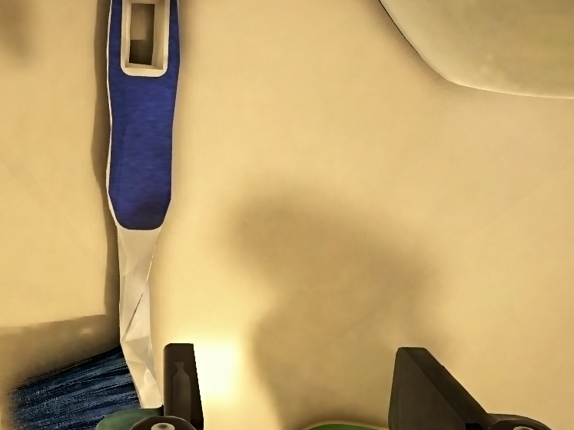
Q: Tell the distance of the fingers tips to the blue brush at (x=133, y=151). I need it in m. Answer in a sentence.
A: Measured at the fingertips, my distance to the blue brush at (x=133, y=151) is 0.128 metres.
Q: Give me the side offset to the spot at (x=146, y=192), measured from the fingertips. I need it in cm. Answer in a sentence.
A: Measured left/right from the fingertips, the spot at (x=146, y=192) sits 3.4 centimetres to the left.
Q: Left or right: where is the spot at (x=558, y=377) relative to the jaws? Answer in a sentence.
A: To line up with the spot at (x=558, y=377), the gripper must shift right.
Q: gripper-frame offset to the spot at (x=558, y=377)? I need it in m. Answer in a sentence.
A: Move 0.157 metres to the right, 0.078 metres down and 0.156 metres forward.
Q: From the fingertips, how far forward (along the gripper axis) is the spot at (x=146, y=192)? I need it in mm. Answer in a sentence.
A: Only counting the approach direction, the spot at (x=146, y=192) is forward of the fingertip plane by 117 millimetres.
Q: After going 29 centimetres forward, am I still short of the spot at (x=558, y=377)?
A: no
